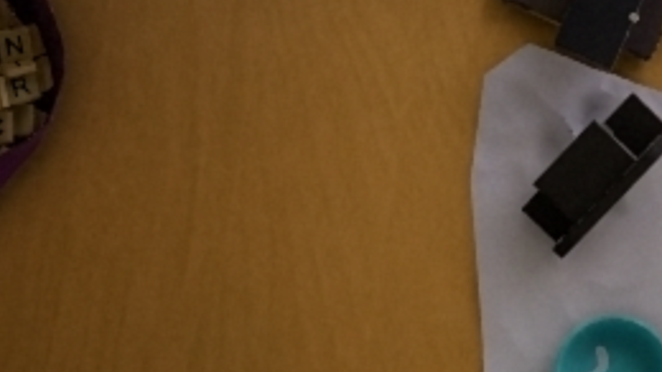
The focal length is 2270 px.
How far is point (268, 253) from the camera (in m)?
1.374
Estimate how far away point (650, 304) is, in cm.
138.6
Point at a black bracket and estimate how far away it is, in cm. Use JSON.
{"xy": [632, 146], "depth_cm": 137.0}
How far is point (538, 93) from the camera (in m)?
1.393
